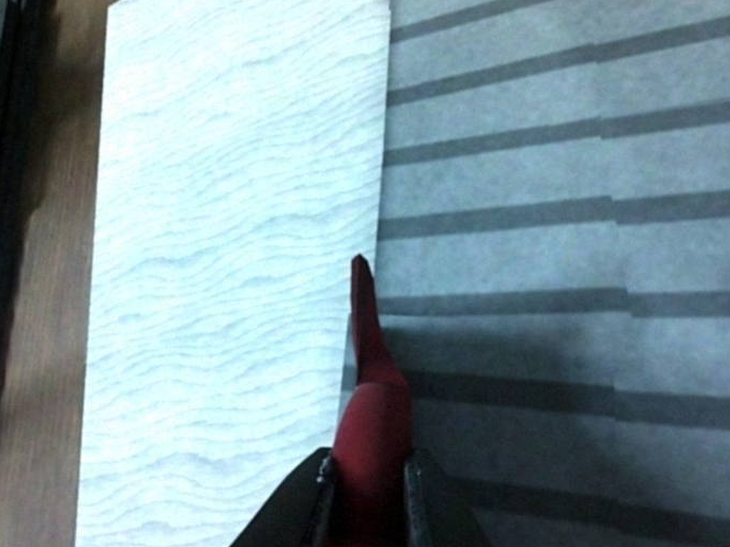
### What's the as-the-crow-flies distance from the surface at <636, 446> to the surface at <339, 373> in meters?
0.088 m

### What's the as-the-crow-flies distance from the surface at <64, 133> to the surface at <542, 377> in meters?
0.441 m

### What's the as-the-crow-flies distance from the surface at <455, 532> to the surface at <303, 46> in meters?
0.211 m

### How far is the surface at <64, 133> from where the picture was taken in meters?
0.453 m

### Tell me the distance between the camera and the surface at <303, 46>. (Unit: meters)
0.233 m

